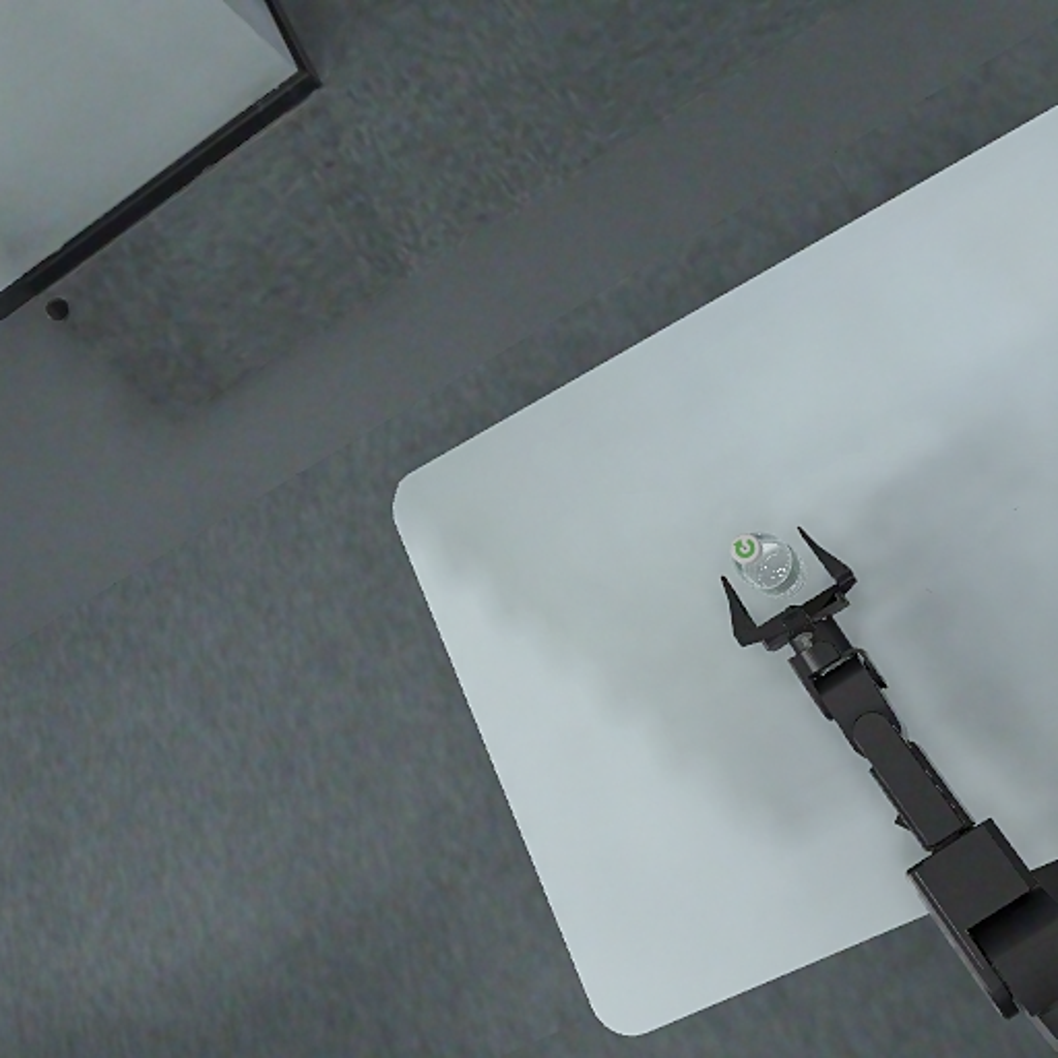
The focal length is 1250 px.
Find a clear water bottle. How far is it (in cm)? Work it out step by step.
Pixel: (767, 577)
Endpoints: (754, 586), (787, 545)
Apparent size = sqrt((787 - 754)**2 + (586 - 545)**2) = 53 px
Actual size ~ 5.7 cm
Distance from the camera = focal length * actual size / apparent size = 1250 * 5.7 / 53 = 134.4 cm
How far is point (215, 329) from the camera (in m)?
2.725
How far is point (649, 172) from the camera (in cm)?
241.3
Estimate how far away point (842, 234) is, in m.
1.531
